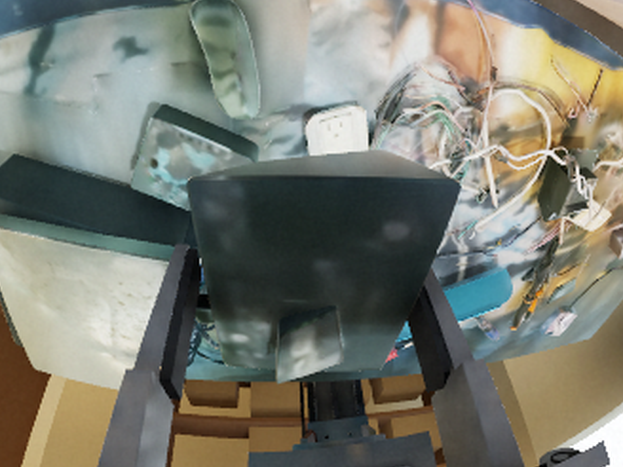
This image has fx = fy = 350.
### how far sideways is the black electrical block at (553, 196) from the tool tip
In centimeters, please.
right by 35.3 centimeters

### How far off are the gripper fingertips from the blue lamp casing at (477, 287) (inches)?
17.4 inches

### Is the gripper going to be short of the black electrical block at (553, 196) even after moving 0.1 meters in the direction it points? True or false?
true

